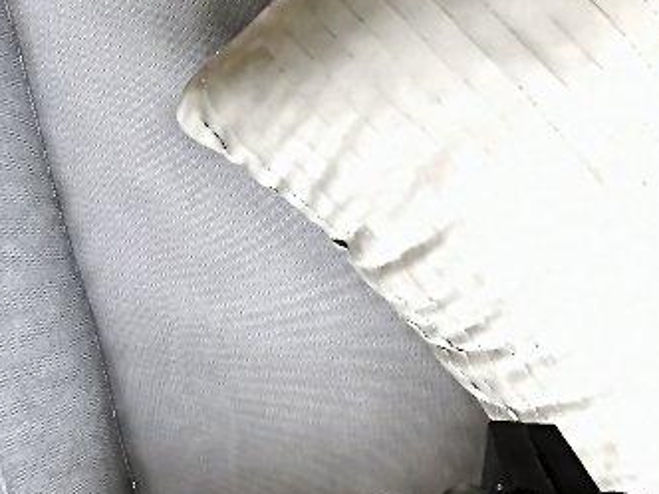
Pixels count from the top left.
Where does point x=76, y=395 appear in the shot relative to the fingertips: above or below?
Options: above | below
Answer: above
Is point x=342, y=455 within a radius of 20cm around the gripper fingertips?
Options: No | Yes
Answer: No
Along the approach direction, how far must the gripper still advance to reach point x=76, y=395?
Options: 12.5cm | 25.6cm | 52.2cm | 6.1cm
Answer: 25.6cm
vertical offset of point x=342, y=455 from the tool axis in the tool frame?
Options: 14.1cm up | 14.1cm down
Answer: 14.1cm down
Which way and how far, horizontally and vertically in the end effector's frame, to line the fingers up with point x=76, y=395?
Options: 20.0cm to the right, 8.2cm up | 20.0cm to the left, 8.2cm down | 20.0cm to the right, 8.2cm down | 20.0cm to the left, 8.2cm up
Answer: 20.0cm to the left, 8.2cm down
